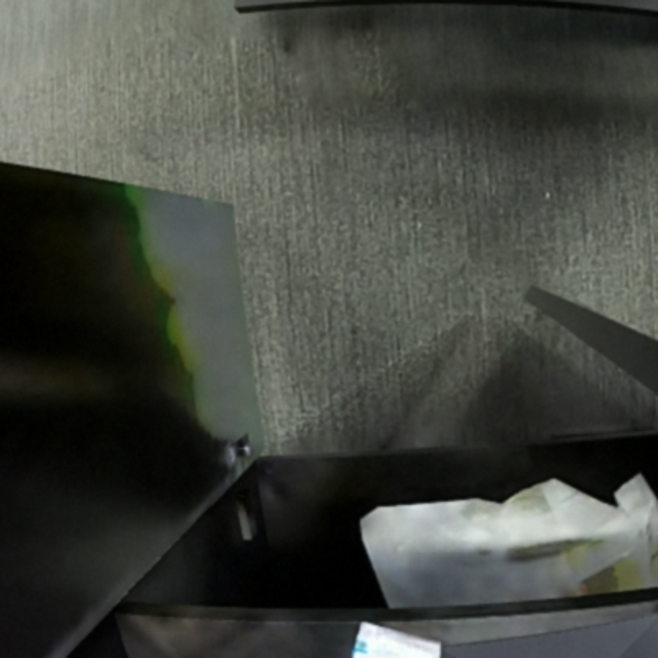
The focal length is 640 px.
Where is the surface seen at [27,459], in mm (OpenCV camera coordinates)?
(-186, 76, 356)

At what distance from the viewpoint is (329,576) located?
30.95 inches

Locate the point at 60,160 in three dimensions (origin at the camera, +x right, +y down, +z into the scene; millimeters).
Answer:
(-428, -265, 930)

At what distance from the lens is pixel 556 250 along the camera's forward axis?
0.80 meters

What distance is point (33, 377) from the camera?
374mm

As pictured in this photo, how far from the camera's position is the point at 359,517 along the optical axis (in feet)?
2.52

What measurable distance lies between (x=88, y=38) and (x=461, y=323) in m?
0.73

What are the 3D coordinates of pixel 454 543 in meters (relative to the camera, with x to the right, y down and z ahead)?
(0.143, 0.250, 0.703)

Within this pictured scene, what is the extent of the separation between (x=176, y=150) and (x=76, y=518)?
626mm

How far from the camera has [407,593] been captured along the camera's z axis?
2.412 ft

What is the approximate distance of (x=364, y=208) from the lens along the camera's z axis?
0.84m

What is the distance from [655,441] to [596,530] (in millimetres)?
133

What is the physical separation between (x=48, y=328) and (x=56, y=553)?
14.4 cm

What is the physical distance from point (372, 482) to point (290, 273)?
1.000ft

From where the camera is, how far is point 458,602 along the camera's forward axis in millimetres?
712

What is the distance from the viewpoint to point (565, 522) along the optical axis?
2.161ft

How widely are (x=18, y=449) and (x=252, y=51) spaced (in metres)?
0.69

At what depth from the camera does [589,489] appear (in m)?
0.71
